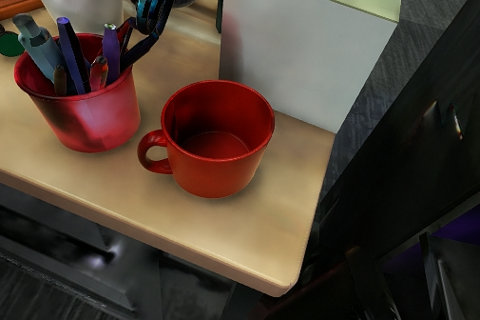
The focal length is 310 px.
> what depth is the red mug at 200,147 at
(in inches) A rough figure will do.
Around 13 inches.
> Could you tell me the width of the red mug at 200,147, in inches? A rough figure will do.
About 4 inches across.
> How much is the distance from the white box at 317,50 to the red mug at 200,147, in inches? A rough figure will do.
It comes to 6 inches.
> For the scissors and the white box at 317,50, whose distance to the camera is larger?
It would be the white box.
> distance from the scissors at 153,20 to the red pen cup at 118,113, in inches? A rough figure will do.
The distance is about 4 inches.
